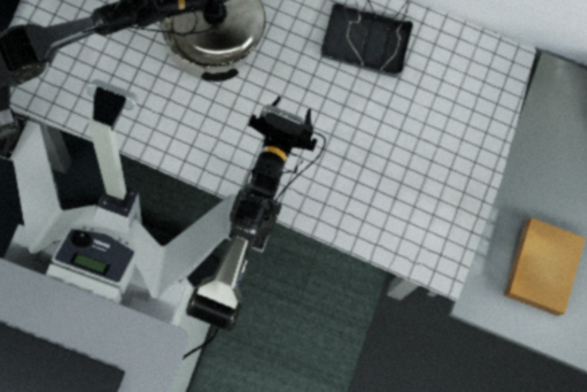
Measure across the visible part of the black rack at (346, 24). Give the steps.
True span: about 19.7 cm
Opposite edges: (329, 18), (408, 41)
Apparent span = sqrt((408 - 329)^2 + (41 - 18)^2) = 82 px
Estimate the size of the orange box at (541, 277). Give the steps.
True span: about 18.7 cm
Opposite edges: (533, 307), (557, 226)
Apparent span = sqrt((557 - 533)^2 + (307 - 226)^2) = 84 px
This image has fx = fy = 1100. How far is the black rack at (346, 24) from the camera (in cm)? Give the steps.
Depth = focal length * true span / apparent span = 1100 * 19.7 / 82 = 264.3 cm
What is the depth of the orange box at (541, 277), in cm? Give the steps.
Depth = focal length * true span / apparent span = 1100 * 18.7 / 84 = 244.9 cm
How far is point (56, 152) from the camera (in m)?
3.017
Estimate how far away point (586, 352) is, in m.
2.450
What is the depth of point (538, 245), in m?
2.467
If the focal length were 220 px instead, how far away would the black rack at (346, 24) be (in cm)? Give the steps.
Depth = focal length * true span / apparent span = 220 * 19.7 / 82 = 52.9 cm
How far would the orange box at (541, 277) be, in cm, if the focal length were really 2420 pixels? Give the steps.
Depth = focal length * true span / apparent span = 2420 * 18.7 / 84 = 538.7 cm
